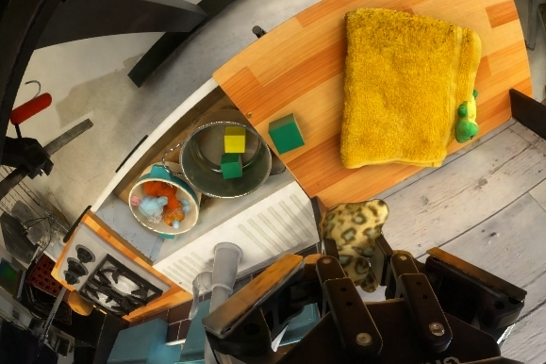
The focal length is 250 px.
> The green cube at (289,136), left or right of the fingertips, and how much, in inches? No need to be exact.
Roughly 2 inches to the left for the green cube at (289,136).
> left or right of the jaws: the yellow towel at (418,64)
Right, judging by the image.
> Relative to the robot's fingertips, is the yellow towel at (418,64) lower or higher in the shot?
The yellow towel at (418,64) is higher in the shot.
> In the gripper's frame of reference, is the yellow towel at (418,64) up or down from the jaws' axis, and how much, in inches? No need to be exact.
Approximately 6 inches up.
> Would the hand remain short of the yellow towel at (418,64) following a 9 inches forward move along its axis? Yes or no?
No.
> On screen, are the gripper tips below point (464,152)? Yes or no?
Yes.
